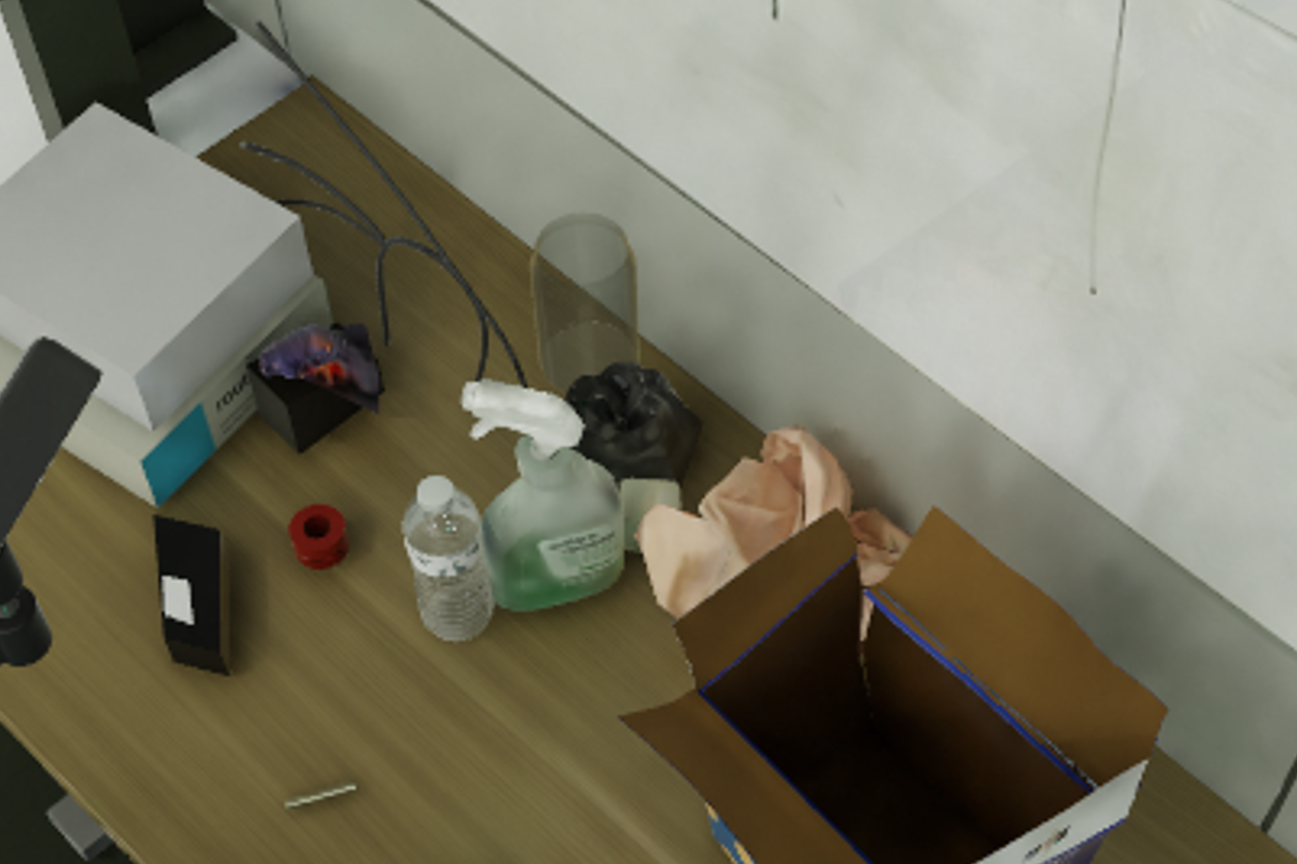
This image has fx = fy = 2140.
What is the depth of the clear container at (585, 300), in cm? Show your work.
Actual size ≈ 8.9 cm
Endpoints: (534, 303), (636, 299)
Size in pixels = √((636 − 534)² + (303 − 299)²) = 102 px
Distance from the camera = focal length × actual size ÷ size in pixels = 2140 × 8.9 ÷ 102 = 186.7 cm
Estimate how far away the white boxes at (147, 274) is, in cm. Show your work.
Actual size ≈ 25.9 cm
Endpoints: (3, 184), (248, 338)
Size in pixels = √((248 − 3)² + (338 − 184)²) = 289 px
Distance from the camera = focal length × actual size ÷ size in pixels = 2140 × 25.9 ÷ 289 = 191.8 cm
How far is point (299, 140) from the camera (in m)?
2.118
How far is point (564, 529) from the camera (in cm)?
171.2
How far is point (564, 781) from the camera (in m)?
1.717
